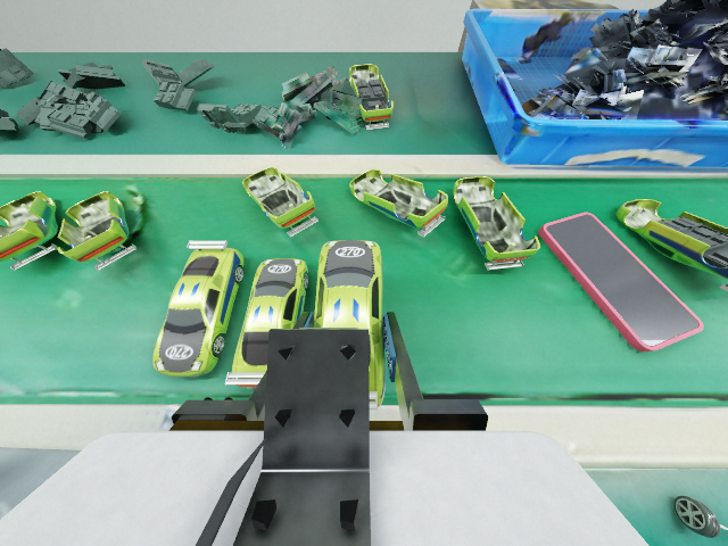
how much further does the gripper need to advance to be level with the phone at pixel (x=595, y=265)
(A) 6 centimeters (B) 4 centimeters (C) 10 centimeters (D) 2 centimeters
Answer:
(C)
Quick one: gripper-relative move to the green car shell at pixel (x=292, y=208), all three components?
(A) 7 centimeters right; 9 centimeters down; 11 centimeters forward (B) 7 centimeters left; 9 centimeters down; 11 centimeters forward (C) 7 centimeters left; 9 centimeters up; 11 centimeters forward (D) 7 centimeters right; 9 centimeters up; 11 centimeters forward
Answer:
(C)
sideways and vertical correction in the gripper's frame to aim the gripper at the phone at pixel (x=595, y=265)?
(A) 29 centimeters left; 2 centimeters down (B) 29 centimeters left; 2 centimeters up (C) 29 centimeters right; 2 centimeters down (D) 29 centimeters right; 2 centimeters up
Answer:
(D)
